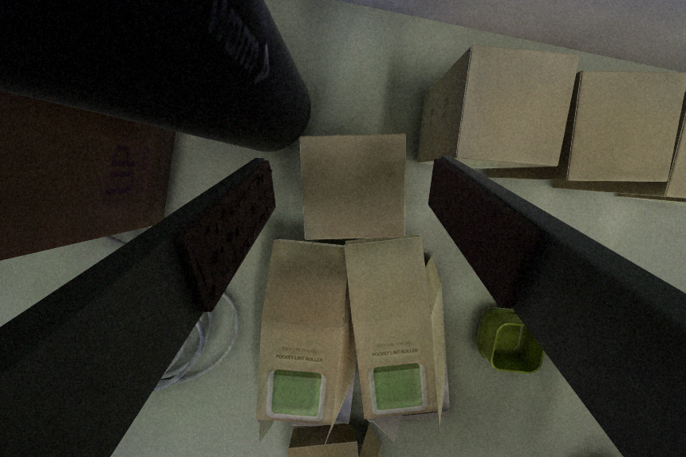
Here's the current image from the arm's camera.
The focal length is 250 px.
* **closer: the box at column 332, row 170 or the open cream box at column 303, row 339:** The box.
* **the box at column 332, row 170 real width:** 0.048 m.
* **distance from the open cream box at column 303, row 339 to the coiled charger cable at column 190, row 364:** 0.106 m.
